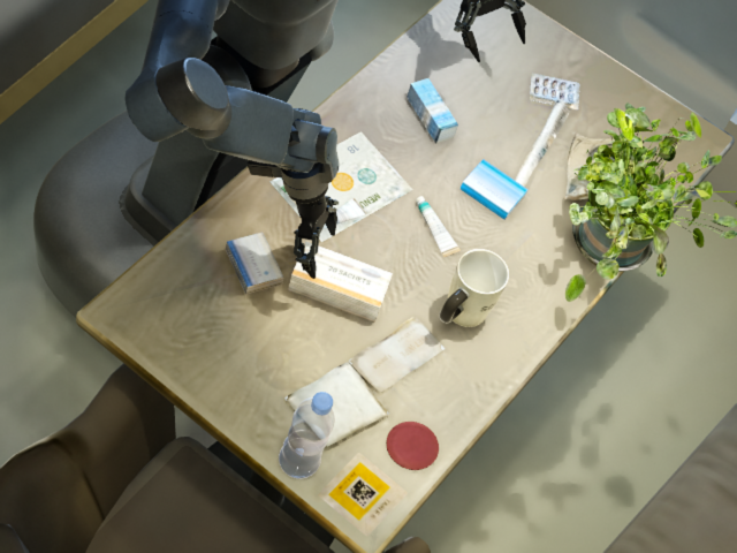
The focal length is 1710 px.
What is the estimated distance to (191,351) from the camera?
112.81 inches

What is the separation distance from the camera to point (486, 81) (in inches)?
130.00

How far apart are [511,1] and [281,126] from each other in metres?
0.729

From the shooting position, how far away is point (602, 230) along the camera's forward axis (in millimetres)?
3029

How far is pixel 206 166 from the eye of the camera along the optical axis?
321.1cm

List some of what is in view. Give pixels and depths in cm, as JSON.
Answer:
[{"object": "flat off-white packet", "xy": [382, 357], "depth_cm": 291.8}, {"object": "green potted plant", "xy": [607, 229], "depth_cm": 301.0}, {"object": "red round coaster", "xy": [412, 436], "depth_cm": 285.3}]

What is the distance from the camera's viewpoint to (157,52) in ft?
7.894

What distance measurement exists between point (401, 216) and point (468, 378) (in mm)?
344

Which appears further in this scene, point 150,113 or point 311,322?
point 311,322

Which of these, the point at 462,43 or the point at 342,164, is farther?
the point at 462,43

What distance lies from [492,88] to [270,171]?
27.58 inches

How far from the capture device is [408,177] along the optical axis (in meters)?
3.143

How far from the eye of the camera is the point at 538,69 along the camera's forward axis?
10.965ft

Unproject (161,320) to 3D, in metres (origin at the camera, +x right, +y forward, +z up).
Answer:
(-0.349, 2.887, -0.075)

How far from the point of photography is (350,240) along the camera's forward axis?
9.991ft

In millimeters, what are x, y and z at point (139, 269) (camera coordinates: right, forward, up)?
(-392, 2933, 13)

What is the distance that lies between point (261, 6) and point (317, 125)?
237mm

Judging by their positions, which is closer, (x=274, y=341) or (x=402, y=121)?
(x=274, y=341)
